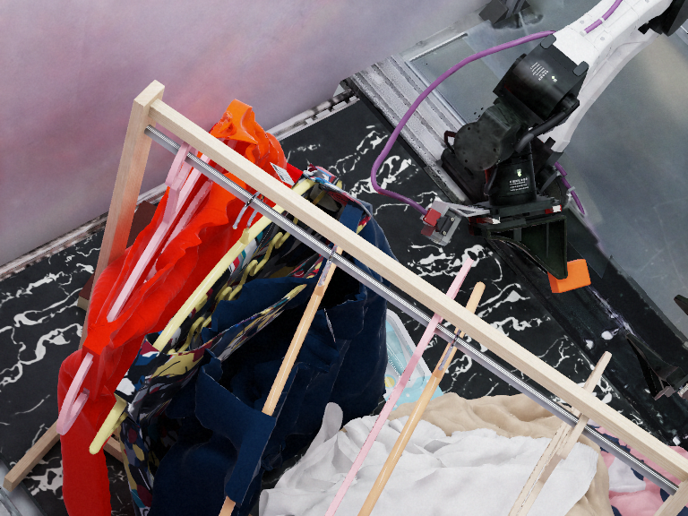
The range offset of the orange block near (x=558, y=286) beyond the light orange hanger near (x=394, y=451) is fifty-four centimetres.
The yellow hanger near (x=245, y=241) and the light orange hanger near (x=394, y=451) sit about twenty-five centimetres from each other.
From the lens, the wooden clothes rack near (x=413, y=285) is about one hundred sixty-two centimetres away.
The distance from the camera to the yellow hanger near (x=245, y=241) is one hundred seventy-four centimetres.
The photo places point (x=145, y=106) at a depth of one hundred sixty-six centimetres.
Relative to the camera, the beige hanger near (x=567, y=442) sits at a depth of one hundred sixty-one centimetres.
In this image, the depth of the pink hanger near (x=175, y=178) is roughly one hundred sixty-nine centimetres.
